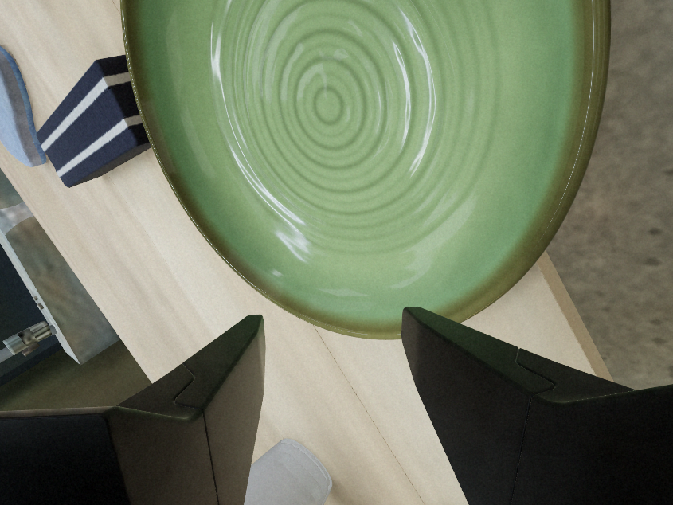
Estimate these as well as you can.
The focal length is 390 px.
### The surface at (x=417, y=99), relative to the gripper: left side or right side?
right

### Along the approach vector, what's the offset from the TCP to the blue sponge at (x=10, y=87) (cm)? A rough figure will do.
31 cm

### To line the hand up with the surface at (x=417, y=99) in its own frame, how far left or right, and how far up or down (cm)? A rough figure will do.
right: 4 cm, up: 6 cm

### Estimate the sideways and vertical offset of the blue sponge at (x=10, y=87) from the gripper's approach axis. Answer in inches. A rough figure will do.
left: 11 in, up: 3 in

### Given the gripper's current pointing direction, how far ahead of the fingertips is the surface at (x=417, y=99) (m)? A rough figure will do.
0.06 m

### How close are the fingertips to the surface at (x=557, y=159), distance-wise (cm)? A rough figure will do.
8 cm

